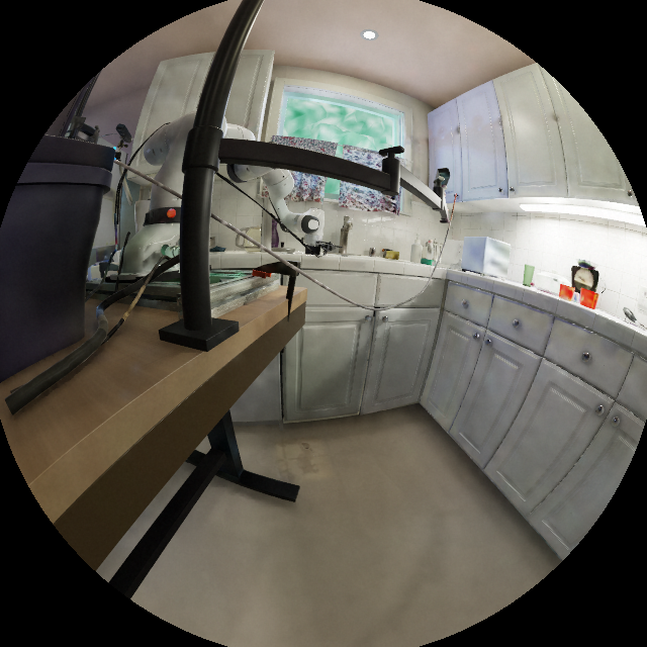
The distance from the camera to the base cabinet door at pixel (498, 375) is seventy-seven centimetres.
Looking through the camera, point (532, 189) is about sixty-nine centimetres away.
Measured from the camera, the farther of point (408, 278) and point (223, 215) is point (223, 215).
